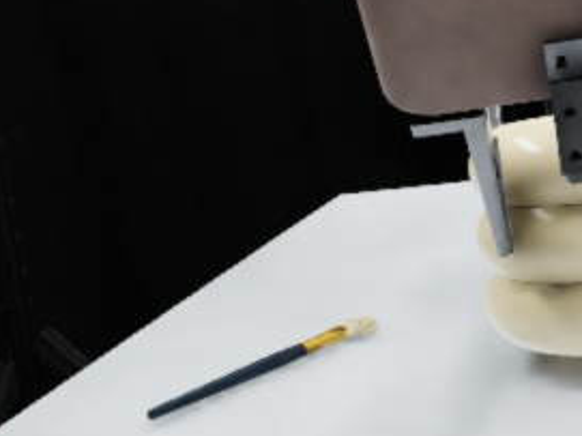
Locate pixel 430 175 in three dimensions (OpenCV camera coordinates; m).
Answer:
(0.267, -0.082, 2.249)

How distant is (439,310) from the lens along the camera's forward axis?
679 millimetres

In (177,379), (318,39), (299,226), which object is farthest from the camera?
(318,39)

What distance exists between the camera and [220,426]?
1.743ft

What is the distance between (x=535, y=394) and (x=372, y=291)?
246mm

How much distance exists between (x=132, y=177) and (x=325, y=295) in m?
1.726

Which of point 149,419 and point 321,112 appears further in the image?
point 321,112

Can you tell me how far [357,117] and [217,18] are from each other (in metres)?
0.339

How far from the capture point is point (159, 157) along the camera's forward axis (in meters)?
2.425

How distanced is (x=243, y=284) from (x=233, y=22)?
1.536 m

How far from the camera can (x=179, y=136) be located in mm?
2397

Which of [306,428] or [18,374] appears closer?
[306,428]

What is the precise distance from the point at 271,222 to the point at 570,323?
188.1 centimetres

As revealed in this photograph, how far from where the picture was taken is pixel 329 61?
88.29 inches

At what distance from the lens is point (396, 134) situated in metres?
2.266

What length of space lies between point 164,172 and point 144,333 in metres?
1.719

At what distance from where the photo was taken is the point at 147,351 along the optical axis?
685 millimetres

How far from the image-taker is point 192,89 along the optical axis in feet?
7.678

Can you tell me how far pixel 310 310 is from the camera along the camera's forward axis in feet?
2.379

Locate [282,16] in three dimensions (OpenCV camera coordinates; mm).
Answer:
(-17, -394, 2269)

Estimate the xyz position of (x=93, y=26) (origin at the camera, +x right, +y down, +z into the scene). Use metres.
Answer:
(-0.407, -0.394, 2.379)

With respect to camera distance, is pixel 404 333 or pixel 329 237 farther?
pixel 329 237

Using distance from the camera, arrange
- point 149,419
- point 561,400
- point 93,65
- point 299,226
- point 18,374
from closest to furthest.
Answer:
1. point 561,400
2. point 149,419
3. point 299,226
4. point 18,374
5. point 93,65
